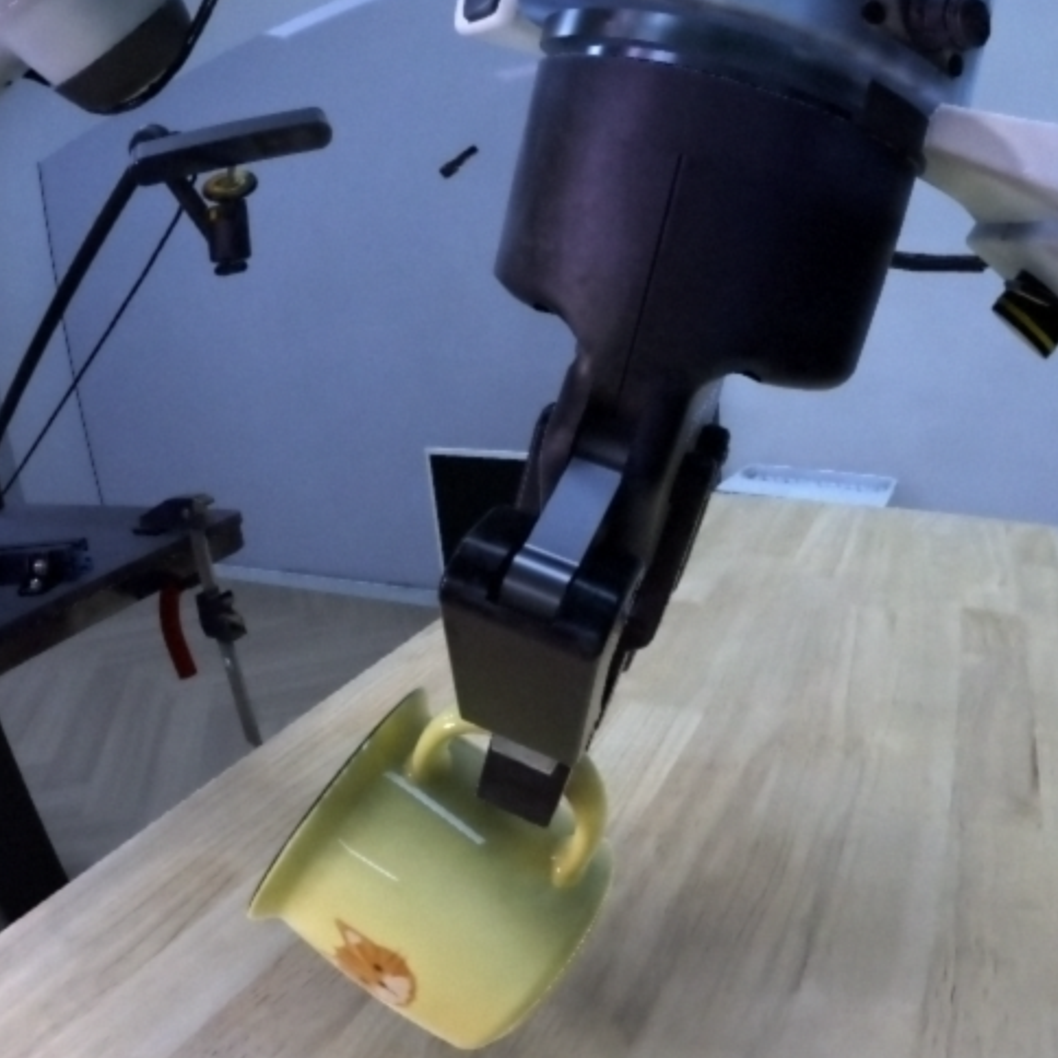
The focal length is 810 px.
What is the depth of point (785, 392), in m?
1.673
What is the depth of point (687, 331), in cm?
11.7
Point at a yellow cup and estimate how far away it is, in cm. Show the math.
Pixel: (457, 895)
Edge pixels: (332, 779), (586, 942)
Span in the image = √((586 − 332)² + (942 − 779)²) = 302 px
True span ≈ 8.5 cm
Depth = focal length × true span ÷ span in the image = 810 × 8.5 ÷ 302 = 22.8 cm
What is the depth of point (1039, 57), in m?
1.027
